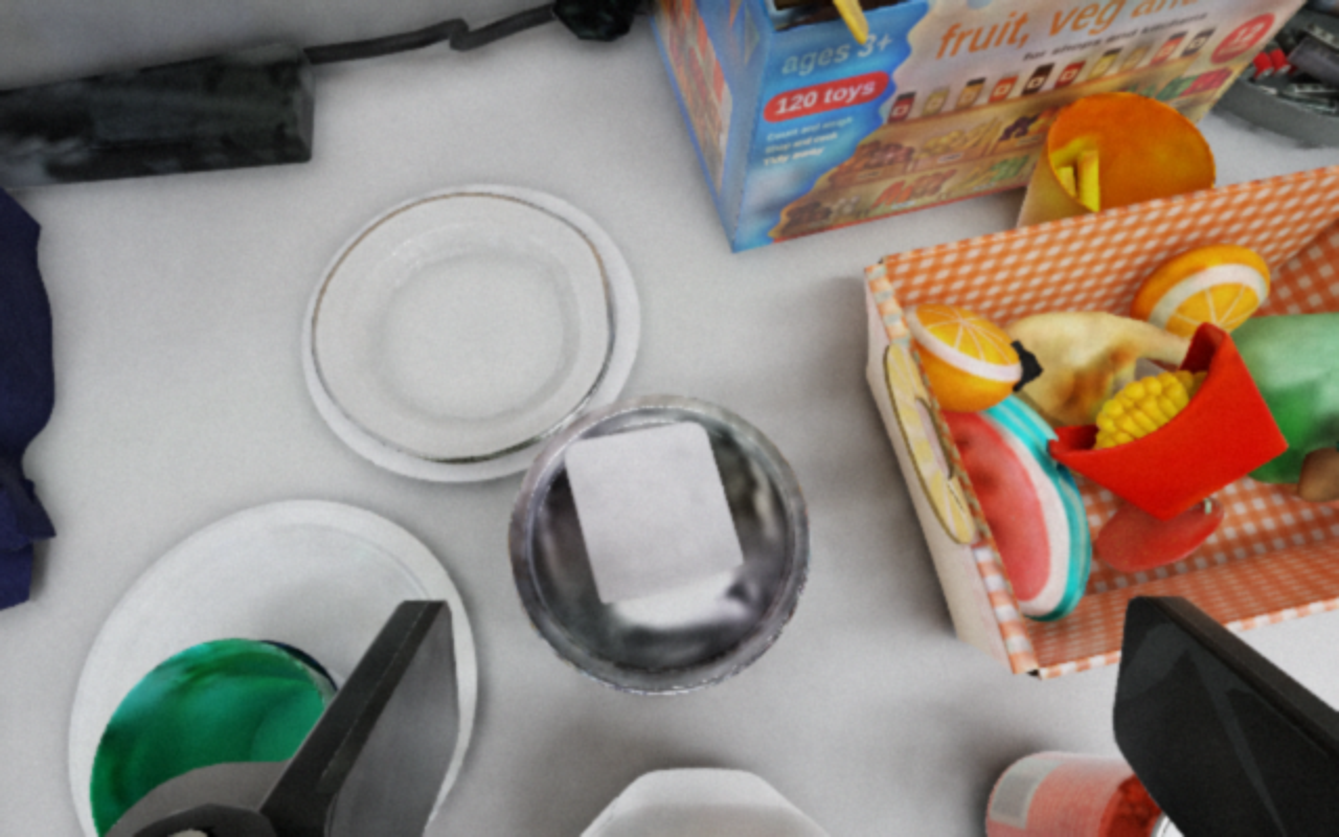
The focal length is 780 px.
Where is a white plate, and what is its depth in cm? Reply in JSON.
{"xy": [436, 329], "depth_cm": 42.5}
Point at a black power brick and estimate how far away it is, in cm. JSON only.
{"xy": [264, 120], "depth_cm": 44.3}
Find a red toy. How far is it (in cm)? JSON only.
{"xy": [1149, 463], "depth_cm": 33.6}
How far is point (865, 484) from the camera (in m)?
0.400
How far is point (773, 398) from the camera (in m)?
0.416
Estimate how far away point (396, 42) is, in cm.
48.1
